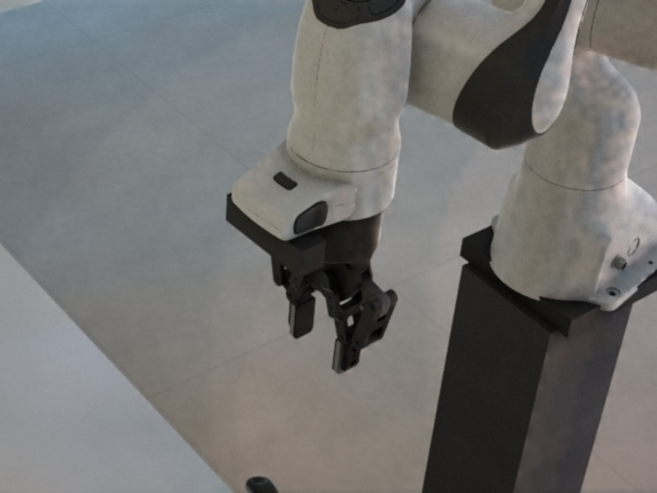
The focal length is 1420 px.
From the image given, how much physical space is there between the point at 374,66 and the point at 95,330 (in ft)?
6.277

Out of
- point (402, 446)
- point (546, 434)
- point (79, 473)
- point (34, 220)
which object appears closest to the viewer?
point (79, 473)

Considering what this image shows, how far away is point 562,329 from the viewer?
152.3 centimetres

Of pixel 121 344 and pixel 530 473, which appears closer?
pixel 530 473

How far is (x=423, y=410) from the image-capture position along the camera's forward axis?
107.53 inches

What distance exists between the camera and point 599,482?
2619mm

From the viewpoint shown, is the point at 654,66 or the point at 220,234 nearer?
the point at 654,66

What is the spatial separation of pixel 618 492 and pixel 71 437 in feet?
4.811

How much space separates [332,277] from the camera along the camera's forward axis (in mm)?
1148

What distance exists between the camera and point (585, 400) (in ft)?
5.479

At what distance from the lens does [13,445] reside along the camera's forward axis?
1.377 meters

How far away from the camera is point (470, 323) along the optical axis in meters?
1.633

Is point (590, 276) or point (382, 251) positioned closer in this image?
point (590, 276)

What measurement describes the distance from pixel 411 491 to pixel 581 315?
43.93 inches

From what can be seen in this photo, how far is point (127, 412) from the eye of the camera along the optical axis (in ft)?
4.680

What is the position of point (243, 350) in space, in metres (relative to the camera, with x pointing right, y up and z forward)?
(-0.170, -0.208, 2.824)

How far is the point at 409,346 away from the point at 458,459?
1133 mm

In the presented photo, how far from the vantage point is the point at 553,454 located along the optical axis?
1694 millimetres

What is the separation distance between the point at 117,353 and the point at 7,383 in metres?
1.348

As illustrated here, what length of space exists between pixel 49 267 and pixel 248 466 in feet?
2.288

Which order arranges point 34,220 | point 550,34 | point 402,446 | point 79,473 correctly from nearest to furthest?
point 550,34 → point 79,473 → point 402,446 → point 34,220

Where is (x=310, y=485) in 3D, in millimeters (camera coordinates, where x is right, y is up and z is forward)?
(-32, -431, 2552)

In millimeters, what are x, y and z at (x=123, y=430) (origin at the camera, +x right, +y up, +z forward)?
(-204, -183, 1405)
